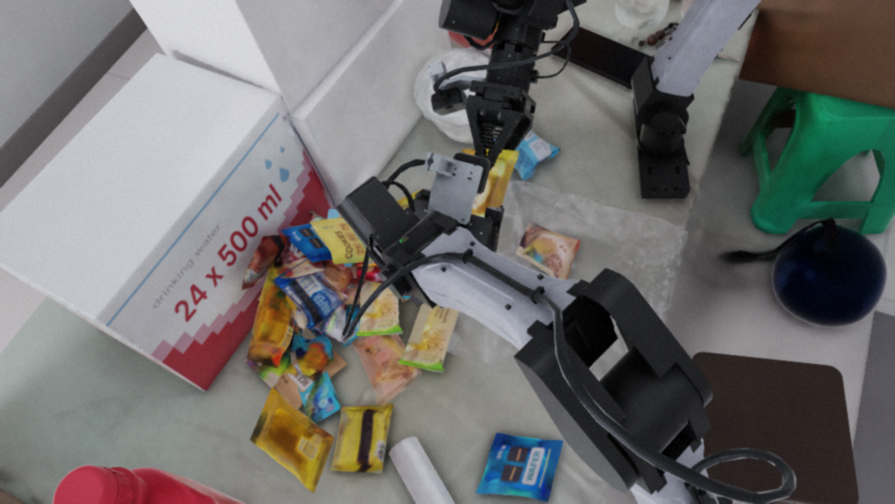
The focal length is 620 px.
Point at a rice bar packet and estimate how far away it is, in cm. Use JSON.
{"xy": [544, 255], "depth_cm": 88.7}
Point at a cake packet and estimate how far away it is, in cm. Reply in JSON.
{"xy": [284, 429], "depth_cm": 80.6}
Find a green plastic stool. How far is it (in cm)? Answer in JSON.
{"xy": [829, 134], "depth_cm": 120.4}
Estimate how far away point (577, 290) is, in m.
0.428
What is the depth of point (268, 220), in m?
0.866
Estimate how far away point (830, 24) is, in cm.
108.0
